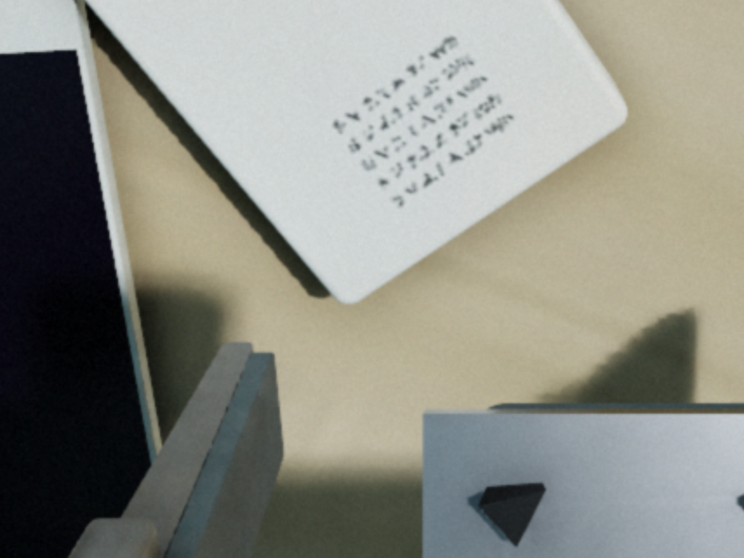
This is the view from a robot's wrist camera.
Your fingertips get to the surface at <228, 96> if you move the hand 5.7 centimetres left, 3.3 centimetres up and 3.9 centimetres forward.
The gap from the gripper tips to the surface at <84, 280> is around 9.6 centimetres.
